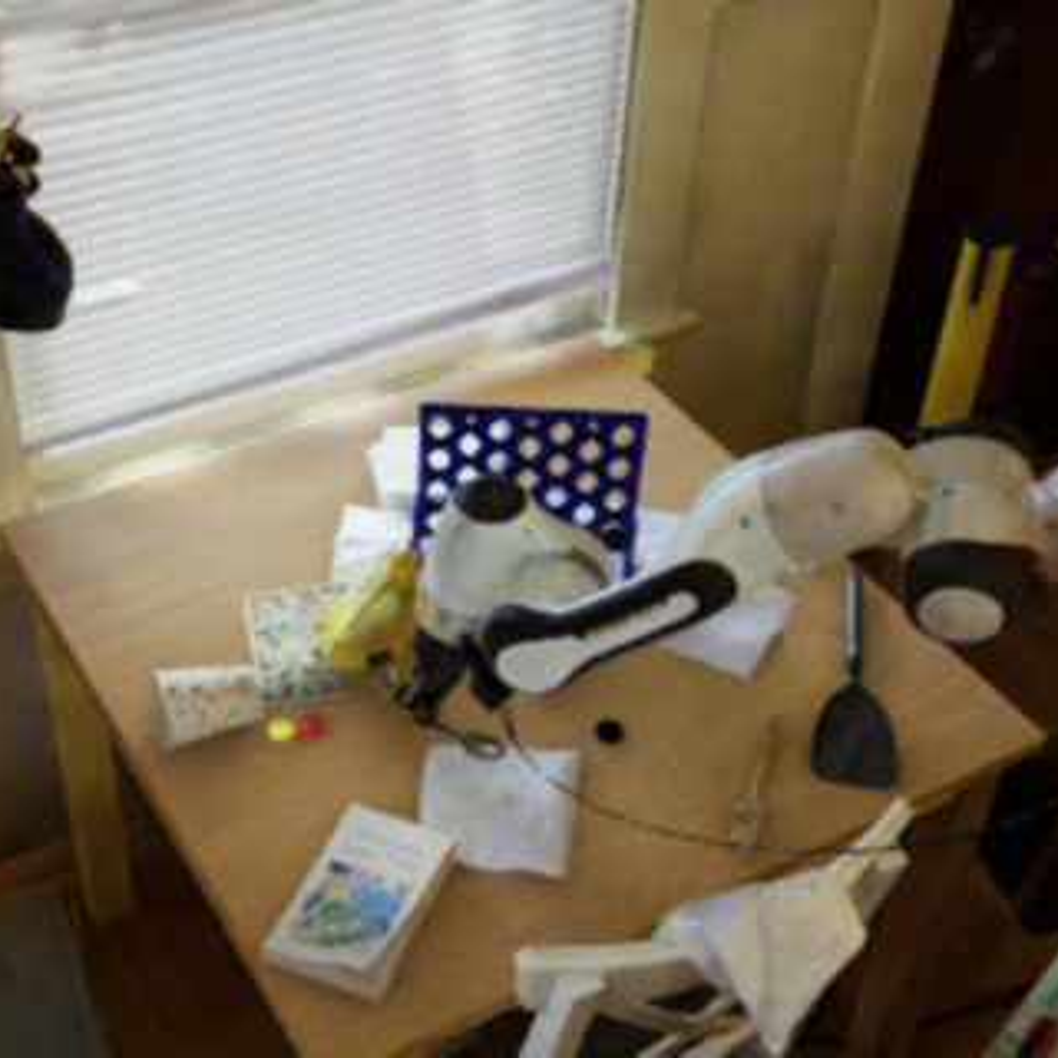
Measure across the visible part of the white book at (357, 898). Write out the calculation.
Real size: about 12.2 cm
Edges: (310, 872), (415, 929)
Size in the image = sqrt((415 - 310)^2 + (929 - 872)^2) = 119 px
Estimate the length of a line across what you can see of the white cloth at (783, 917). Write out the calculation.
Real size: about 15.0 cm
Edges: (718, 991), (827, 869)
Size in the image = sqrt((827 - 718)^2 + (991 - 869)^2) = 164 px
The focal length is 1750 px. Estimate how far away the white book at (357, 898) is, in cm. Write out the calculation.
Depth = focal length * real size / size in the image = 1750 * 12.2 / 119 = 179.4 cm
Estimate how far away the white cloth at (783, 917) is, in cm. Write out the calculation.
Depth = focal length * real size / size in the image = 1750 * 15.0 / 164 = 160.1 cm
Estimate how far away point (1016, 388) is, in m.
3.29
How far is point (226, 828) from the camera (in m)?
1.85
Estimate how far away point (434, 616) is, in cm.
175.3
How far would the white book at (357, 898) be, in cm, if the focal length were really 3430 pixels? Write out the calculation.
Depth = focal length * real size / size in the image = 3430 * 12.2 / 119 = 351.6 cm
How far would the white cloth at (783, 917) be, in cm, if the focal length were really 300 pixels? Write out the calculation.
Depth = focal length * real size / size in the image = 300 * 15.0 / 164 = 27.4 cm
